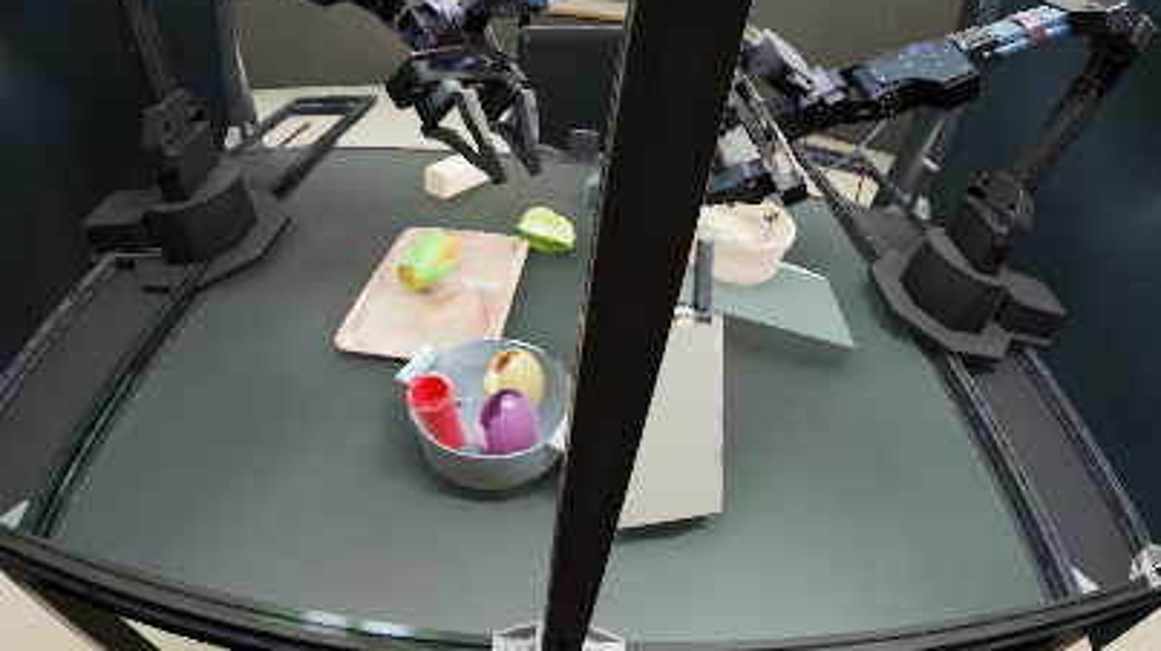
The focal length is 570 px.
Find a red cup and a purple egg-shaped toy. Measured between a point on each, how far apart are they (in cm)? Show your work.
Red cup: pixel (427, 393), depth ≈ 36.9 cm
Purple egg-shaped toy: pixel (520, 427), depth ≈ 36.3 cm
Difference in the image plane ≈ 6.8 cm
Depth difference = 36.9 - 36.3 = 0.6 cm
Distance = sqrt(difference in the image plane^2 + depth difference^2) = sqrt(6.8^2 + 0.6^2) = 6.8 cm
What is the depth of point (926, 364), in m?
0.594
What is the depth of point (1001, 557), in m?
0.408
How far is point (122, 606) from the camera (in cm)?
26.5
